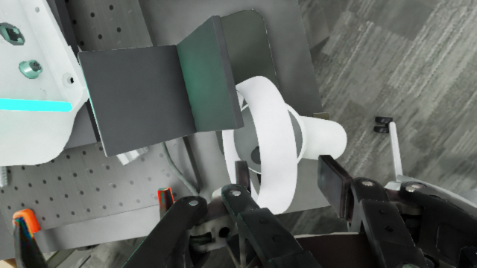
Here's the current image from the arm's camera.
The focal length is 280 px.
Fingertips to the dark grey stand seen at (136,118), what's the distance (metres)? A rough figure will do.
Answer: The dark grey stand seen at (136,118) is 0.10 metres away.
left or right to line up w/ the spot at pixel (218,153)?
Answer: Left for the spot at pixel (218,153).
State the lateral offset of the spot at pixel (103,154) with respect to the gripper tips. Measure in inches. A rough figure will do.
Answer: From here, 7 inches to the left.
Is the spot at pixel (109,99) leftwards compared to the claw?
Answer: Yes
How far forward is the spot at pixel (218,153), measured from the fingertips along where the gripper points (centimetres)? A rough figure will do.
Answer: Approx. 15 centimetres.
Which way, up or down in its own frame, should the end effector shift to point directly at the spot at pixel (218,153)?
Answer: To aim directly at the spot at pixel (218,153), the end effector must shift, in its own frame, down.
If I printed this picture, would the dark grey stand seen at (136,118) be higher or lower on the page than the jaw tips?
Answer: In the picture, the dark grey stand seen at (136,118) appears higher than the jaw tips.
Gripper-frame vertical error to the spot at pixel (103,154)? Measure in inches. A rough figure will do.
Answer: The up/down move of the end effector in its own frame that lines it up with the spot at pixel (103,154) is 2 inches down.
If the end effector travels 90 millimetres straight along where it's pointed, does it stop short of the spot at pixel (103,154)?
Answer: Yes
